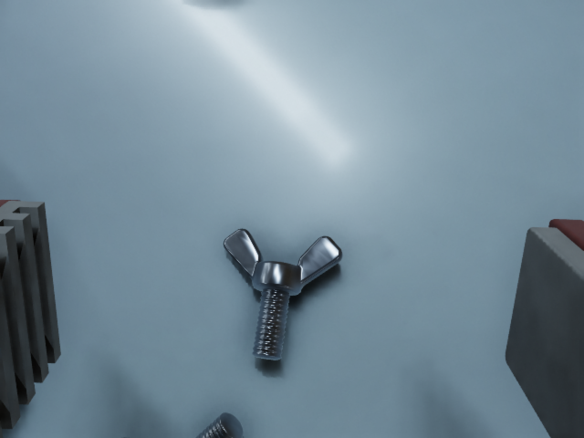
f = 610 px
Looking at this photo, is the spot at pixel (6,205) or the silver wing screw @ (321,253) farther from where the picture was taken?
silver wing screw @ (321,253)
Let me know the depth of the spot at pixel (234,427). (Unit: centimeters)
11.1
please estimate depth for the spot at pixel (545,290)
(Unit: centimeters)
6.5
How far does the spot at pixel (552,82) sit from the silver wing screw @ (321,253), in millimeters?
66
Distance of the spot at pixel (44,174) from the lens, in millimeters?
130
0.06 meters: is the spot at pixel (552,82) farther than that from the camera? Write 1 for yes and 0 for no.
1
